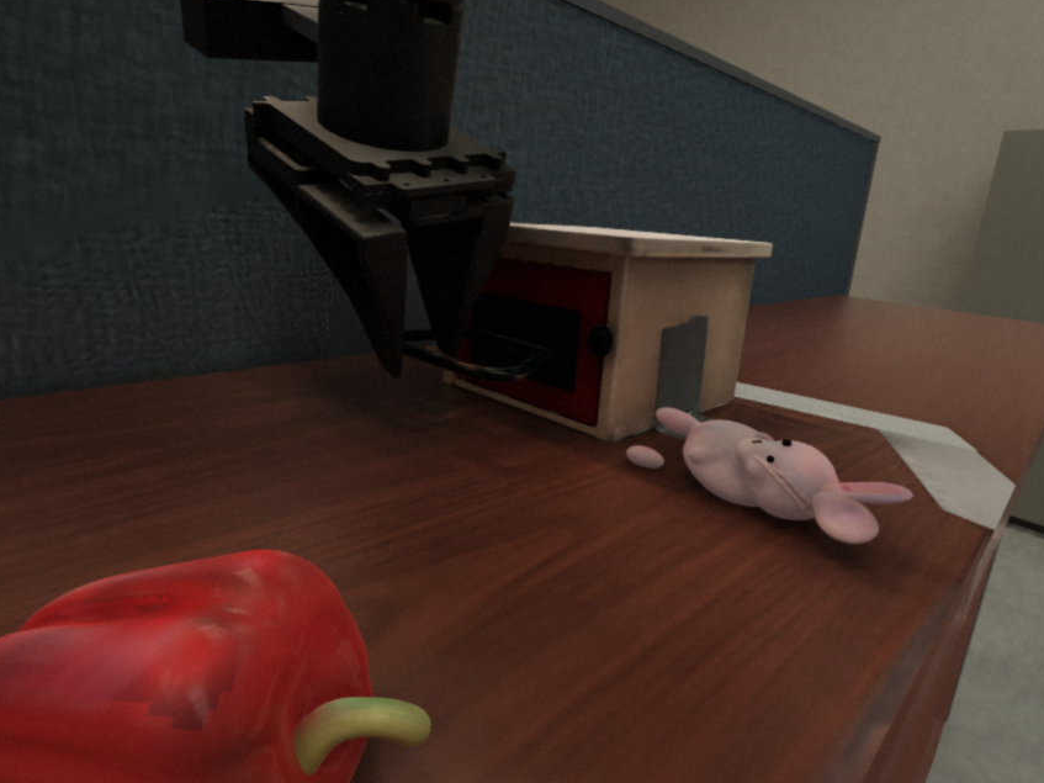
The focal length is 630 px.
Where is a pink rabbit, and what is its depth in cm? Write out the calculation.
Position in the image: (737, 471)
Edge pixels: (764, 510), (789, 440)
Span in pixels = √((789 − 764)² + (510 − 440)²) = 74 px
Physical span ≈ 3.0 cm
Depth = focal length × physical span / span in pixels = 630 × 3.0 / 74 = 25.5 cm
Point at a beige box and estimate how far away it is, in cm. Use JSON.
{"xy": [673, 308], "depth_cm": 34.2}
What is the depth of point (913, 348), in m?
0.693
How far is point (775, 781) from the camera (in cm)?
13.4
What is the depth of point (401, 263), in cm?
26.7
